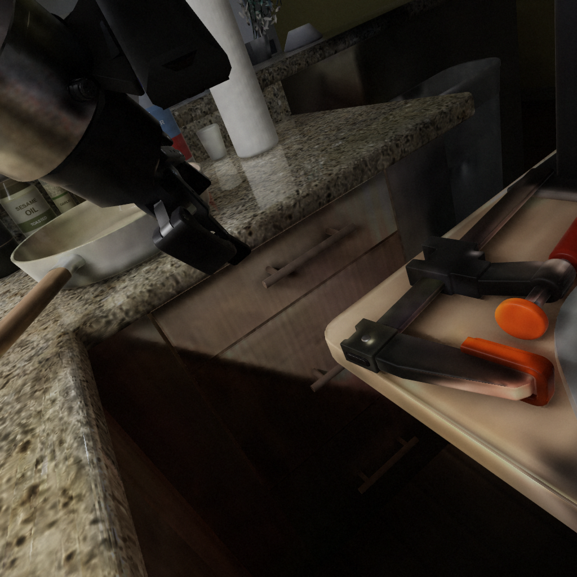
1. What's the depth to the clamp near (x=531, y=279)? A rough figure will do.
24 centimetres
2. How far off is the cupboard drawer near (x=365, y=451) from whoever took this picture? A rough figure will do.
82 centimetres
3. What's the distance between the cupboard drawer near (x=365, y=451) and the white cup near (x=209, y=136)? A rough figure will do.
72 centimetres
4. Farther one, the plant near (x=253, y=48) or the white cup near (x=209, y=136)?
the plant
